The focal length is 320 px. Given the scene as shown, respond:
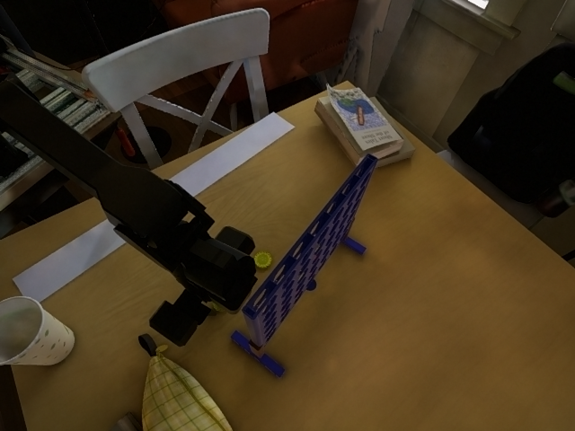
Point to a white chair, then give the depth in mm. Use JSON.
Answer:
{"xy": [139, 74], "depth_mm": 690}

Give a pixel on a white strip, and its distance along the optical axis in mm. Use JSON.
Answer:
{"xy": [97, 241], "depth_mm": 617}

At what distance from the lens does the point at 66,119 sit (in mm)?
736

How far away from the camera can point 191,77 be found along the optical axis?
2.032 meters

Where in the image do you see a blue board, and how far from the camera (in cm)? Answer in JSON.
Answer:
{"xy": [351, 198], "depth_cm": 43.0}

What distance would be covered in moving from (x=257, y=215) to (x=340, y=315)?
0.252m

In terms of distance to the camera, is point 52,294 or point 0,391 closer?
point 52,294

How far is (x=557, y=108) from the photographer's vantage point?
79.1 centimetres

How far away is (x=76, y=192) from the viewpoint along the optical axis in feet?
5.130

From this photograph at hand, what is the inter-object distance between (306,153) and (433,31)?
1.078 metres

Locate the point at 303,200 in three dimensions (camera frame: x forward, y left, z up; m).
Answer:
(0.680, -0.033, 0.031)

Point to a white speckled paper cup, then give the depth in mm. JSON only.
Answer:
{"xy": [24, 332], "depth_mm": 497}

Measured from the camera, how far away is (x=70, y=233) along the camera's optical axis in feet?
2.052

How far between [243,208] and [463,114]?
126.2 centimetres

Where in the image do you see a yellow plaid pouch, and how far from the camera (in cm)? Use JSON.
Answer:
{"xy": [173, 409], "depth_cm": 44.3}

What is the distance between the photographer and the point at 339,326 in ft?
1.803

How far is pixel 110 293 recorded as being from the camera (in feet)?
1.862

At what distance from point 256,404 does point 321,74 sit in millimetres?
1854

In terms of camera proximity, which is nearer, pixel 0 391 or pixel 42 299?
pixel 42 299

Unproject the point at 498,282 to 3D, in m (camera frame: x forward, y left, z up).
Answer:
(0.599, -0.390, -0.124)

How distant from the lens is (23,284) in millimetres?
570

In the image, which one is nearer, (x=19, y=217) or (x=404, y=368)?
(x=404, y=368)
